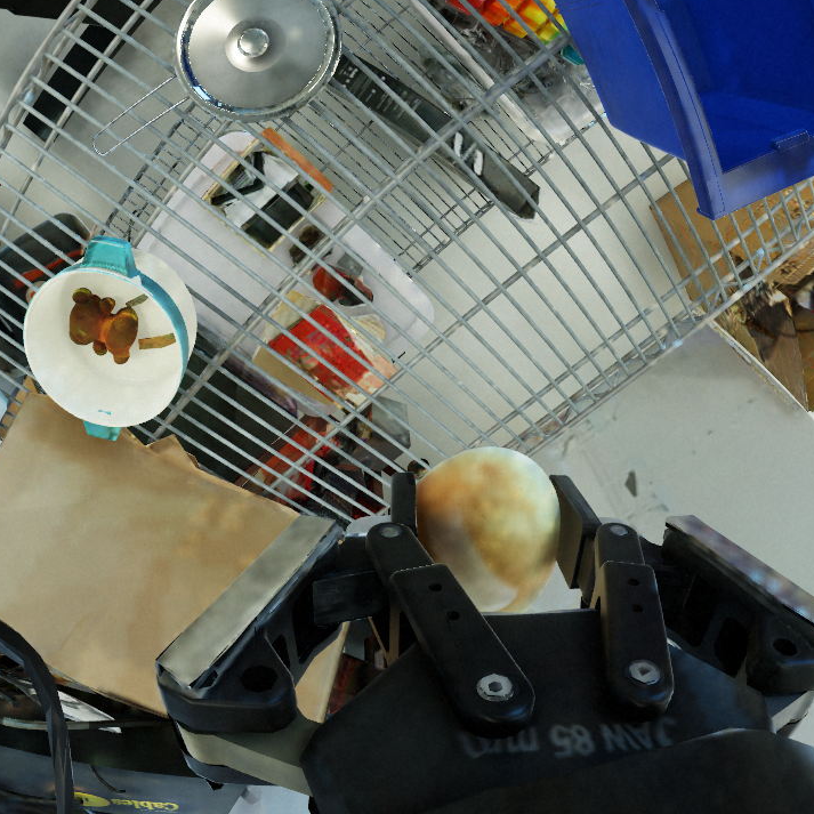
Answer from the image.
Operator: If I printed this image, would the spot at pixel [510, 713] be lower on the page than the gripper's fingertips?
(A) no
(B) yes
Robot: B
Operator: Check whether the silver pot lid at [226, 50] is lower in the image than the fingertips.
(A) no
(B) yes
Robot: A
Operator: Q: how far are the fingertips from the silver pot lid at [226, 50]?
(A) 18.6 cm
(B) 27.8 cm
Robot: B
